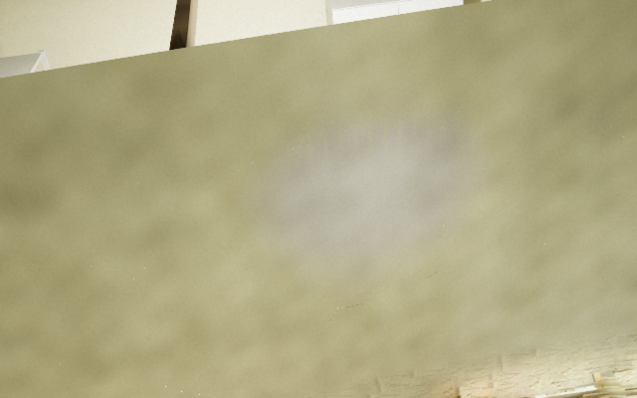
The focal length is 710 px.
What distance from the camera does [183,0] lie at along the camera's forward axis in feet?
8.01

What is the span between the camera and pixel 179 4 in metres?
2.41

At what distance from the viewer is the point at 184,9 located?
92.68 inches

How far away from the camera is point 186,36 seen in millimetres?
2129

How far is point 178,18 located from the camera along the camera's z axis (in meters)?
2.28

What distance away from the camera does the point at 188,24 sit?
7.309 feet

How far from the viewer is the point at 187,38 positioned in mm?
2131

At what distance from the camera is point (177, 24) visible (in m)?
2.23

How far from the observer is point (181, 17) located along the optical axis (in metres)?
2.29

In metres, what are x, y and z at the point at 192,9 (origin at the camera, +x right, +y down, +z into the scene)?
(-0.435, -0.655, 2.447)
